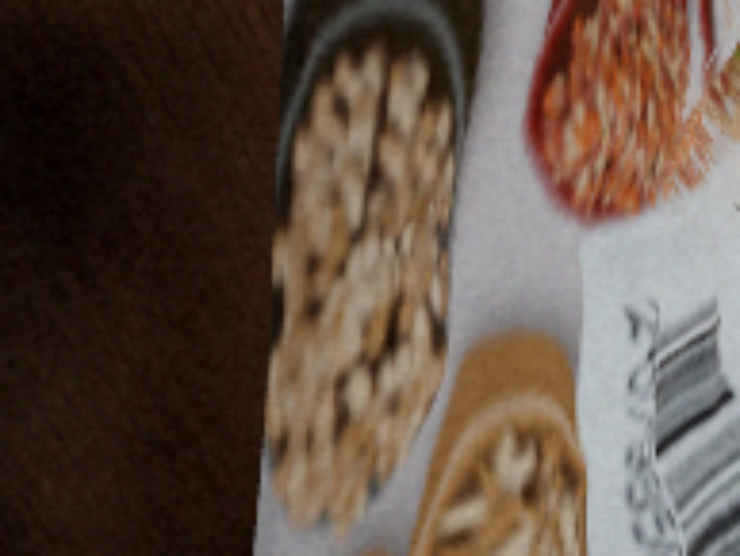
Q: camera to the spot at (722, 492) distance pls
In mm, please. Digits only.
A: 71
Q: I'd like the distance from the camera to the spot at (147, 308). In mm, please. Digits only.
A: 240
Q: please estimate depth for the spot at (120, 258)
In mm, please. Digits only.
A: 237
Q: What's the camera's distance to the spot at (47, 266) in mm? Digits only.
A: 228
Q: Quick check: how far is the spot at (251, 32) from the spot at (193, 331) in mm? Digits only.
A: 50
